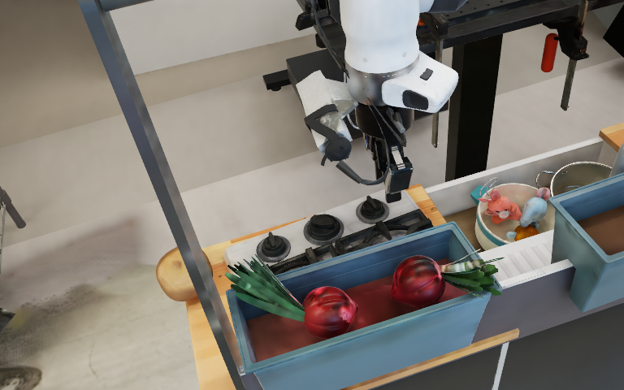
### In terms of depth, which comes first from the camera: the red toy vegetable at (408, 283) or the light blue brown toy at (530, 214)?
red toy vegetable

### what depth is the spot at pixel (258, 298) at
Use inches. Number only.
22.5

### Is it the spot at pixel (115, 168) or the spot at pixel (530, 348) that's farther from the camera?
spot at pixel (115, 168)

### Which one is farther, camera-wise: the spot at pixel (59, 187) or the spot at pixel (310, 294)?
spot at pixel (59, 187)

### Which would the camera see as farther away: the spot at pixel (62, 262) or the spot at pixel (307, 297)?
spot at pixel (62, 262)

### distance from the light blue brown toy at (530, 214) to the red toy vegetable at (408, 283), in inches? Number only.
15.6

